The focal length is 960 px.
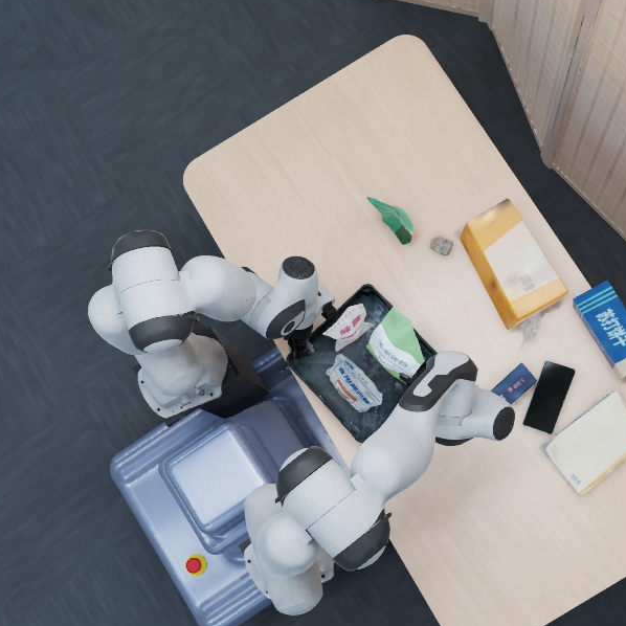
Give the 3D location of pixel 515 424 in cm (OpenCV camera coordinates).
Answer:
(46.6, 25.6, 218.0)

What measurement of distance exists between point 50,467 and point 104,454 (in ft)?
0.59

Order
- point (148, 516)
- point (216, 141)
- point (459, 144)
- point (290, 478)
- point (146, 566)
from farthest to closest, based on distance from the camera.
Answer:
point (216, 141), point (146, 566), point (148, 516), point (459, 144), point (290, 478)

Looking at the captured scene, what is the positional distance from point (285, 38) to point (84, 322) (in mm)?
1168

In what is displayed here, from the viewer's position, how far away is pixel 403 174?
7.692 ft

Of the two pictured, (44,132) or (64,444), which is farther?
(44,132)

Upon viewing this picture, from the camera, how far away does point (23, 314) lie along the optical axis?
319.2cm

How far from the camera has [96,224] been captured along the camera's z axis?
3.22 metres

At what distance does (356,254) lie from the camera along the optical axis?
2.32 m

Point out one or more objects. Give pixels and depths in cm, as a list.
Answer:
- yellow tissue pack [512,285]: 217.9 cm
- white book [612,443]: 212.9 cm
- black slab [544,389]: 217.7 cm
- white food packet [357,395]: 216.3 cm
- dark blue box [512,386]: 216.4 cm

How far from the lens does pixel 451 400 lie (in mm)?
1816

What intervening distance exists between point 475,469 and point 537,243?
0.54 metres

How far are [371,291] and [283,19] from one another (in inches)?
55.11

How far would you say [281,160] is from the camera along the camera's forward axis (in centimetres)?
239.9

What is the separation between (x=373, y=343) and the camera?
2136 millimetres

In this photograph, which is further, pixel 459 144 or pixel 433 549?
pixel 459 144

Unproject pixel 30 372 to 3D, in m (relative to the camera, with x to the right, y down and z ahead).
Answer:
(-0.922, 0.194, 3.147)

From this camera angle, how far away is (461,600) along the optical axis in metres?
2.12
